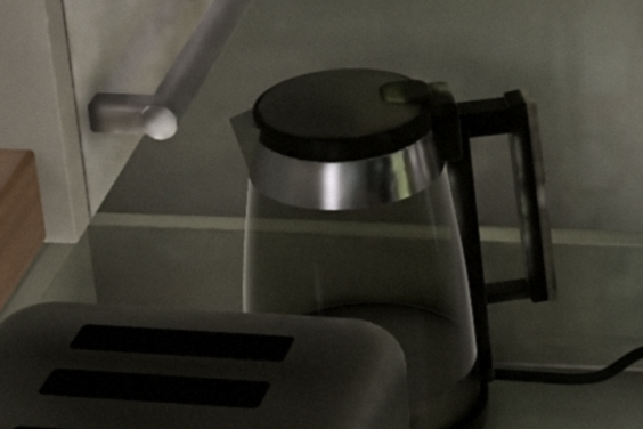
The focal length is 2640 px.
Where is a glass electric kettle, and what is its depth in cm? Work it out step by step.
Position in the image: (335, 186)
Endpoints: (243, 279), (554, 257)
Apparent span = √((554 − 243)² + (279 − 257)²) = 312 px
Physical span ≈ 22.0 cm
Depth = focal length × physical span / apparent span = 2640 × 22.0 / 312 = 186.2 cm
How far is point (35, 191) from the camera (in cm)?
105.2
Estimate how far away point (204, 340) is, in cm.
161.3
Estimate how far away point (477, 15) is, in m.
1.849
